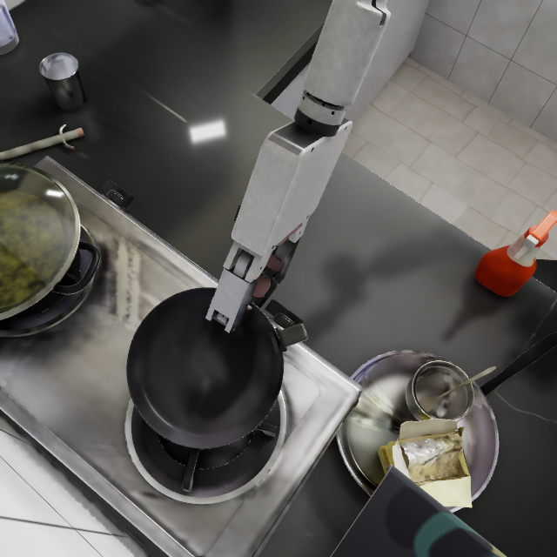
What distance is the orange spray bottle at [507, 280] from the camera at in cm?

96.6

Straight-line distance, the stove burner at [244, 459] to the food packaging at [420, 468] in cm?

24.2

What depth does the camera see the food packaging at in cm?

75.7

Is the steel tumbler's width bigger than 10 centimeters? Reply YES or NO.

NO.

